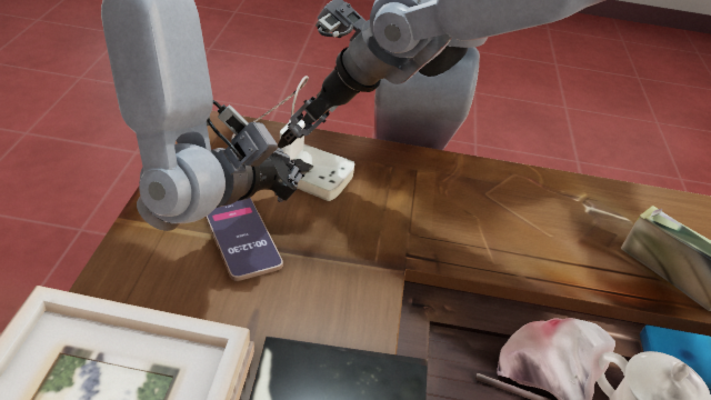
**Give the depth of the tissue box at x=658, y=249 relative to the camera. Tell me briefly.**
Depth: 91.2 centimetres.

**Assess if the point at x=646, y=266 is at a larger distance from the camera than the white pink plastic bag at x=563, y=356.**
yep

**I want to know how far the smartphone at x=236, y=240 is from the camera. Tell me briefly.**
Close to 87.7 centimetres.

**Range to the point at x=528, y=25? Tell me briefly.**
Maybe 67.6 centimetres.

**What's the range from the camera to the point at x=444, y=103? Tell me briefly.**
Around 105.9 centimetres.

**what's the real distance the white pink plastic bag at x=563, y=356 to the point at x=528, y=25
Tell me briefly.**
Estimated: 40.9 centimetres.

**Next, the distance between the thin pale rod at x=536, y=397 and the point at x=608, y=141. Tell me briefly.**
Close to 196.1 centimetres.

